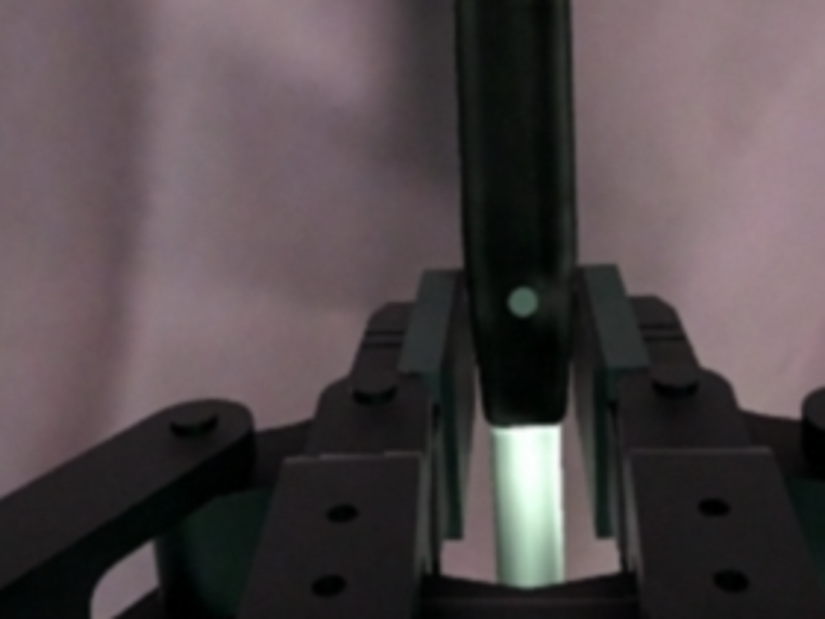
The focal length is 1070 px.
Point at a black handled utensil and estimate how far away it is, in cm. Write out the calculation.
Location: (521, 148)
Edges: (458, 154), (575, 150)
Size in the image = √((575 - 458)² + (154 - 150)²) = 117 px
Physical size ≈ 1.6 cm
Depth = focal length × physical size / size in the image = 1070 × 1.6 / 117 = 14.6 cm
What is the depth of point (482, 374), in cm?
14.7
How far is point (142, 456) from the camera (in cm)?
10.5
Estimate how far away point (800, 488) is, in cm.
10.4
